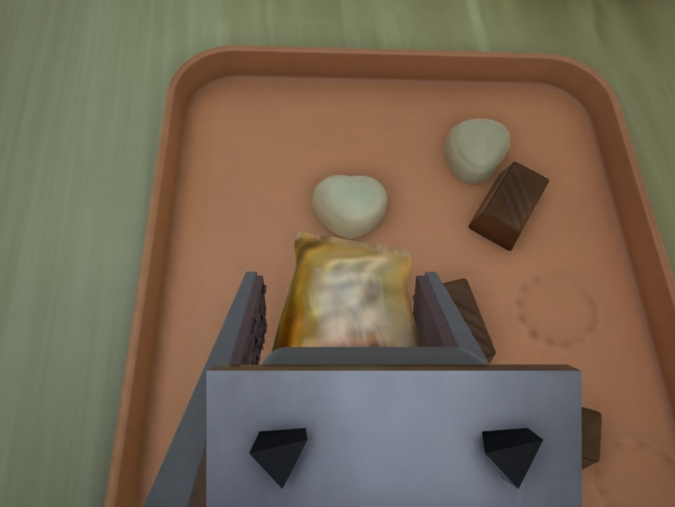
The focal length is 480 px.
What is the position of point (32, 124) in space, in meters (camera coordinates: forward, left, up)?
(0.239, 0.154, 0.065)

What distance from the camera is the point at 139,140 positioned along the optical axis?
239mm

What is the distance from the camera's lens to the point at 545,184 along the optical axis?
0.723ft

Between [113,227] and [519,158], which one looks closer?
[113,227]

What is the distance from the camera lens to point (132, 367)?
0.583 ft

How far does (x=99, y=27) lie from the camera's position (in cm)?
26.6

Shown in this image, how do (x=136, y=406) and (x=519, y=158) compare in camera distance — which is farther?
(x=519, y=158)

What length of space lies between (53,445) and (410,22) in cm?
27.4

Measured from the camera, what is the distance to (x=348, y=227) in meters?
0.213

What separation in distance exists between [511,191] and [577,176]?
0.157 ft

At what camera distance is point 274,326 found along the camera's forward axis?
8.00 inches

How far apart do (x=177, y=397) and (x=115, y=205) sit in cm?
9.5

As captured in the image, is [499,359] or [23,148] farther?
[23,148]

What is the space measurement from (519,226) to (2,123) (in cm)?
25.4

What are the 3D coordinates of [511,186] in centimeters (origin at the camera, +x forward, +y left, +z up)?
(21.9, -7.8, 3.0)

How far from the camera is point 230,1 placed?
10.99 inches

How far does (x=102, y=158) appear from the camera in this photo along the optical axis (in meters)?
0.234
